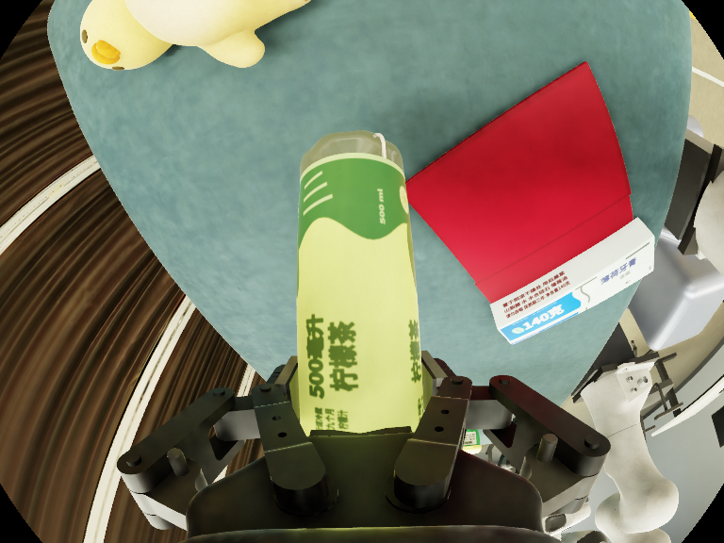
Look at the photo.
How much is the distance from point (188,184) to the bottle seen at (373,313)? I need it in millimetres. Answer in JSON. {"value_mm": 276}
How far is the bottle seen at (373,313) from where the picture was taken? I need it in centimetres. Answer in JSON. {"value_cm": 11.2}
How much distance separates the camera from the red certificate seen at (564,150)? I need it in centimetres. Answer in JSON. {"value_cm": 20.2}
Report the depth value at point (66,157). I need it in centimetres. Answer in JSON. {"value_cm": 46.5}
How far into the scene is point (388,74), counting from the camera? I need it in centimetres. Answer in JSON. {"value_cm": 19.0}
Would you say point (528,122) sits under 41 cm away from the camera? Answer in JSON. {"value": true}
